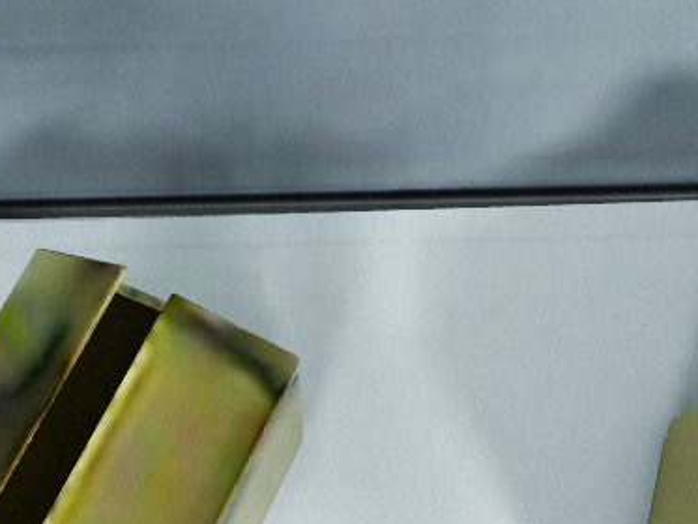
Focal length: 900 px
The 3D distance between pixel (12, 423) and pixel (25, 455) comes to 0.8 in.
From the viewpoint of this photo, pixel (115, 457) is 8.2 in away.
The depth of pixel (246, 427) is 8.7 in.
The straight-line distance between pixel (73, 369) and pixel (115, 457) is 1.2 in.
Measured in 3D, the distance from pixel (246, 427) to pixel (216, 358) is 0.7 in.
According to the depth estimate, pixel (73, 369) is 9.0 in from the camera.
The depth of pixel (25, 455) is 8.7 in.
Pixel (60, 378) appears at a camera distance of 8.1 in.
